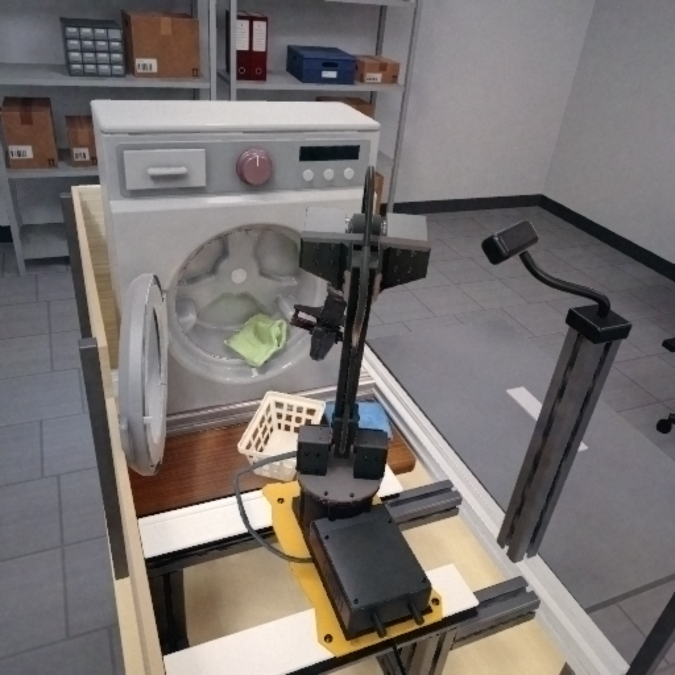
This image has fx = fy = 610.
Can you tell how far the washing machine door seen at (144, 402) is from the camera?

658 millimetres

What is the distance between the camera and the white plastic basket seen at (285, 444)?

987 millimetres

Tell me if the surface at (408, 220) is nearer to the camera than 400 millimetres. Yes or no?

no

